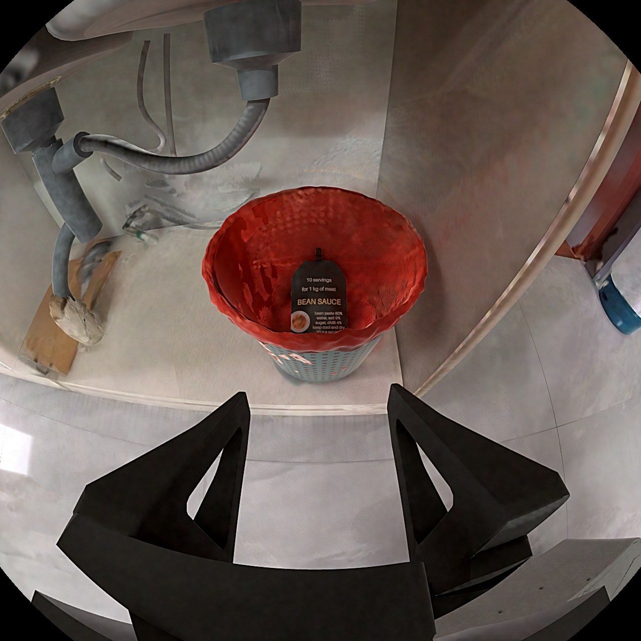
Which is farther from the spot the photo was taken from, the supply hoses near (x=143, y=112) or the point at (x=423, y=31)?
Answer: The farther one is the supply hoses near (x=143, y=112).
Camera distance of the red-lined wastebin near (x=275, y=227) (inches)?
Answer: It's roughly 17.0 inches from the lens.
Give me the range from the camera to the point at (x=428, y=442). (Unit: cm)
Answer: Maybe 6.8 centimeters.
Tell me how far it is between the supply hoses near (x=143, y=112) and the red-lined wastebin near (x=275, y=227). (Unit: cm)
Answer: Estimated: 36.5 centimeters.
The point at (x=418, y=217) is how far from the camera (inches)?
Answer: About 14.8 inches.
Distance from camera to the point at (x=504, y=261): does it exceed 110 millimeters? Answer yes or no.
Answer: Yes.
